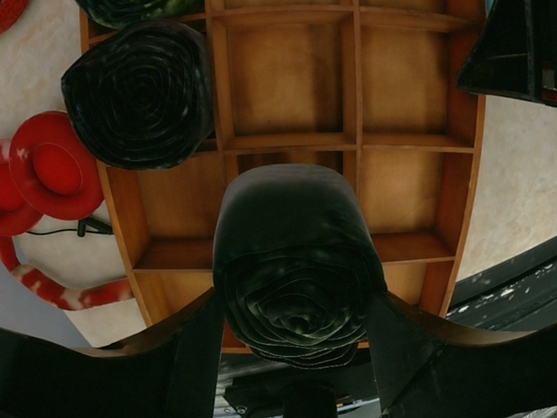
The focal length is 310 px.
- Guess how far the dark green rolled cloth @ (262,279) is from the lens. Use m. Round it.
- About 0.12 m
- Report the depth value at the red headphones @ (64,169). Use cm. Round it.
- About 20 cm
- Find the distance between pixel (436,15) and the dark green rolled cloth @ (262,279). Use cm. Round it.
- About 18 cm
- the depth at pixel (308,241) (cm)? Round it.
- About 11 cm
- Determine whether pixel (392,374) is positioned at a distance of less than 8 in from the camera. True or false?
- True
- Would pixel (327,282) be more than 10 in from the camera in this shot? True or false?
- False
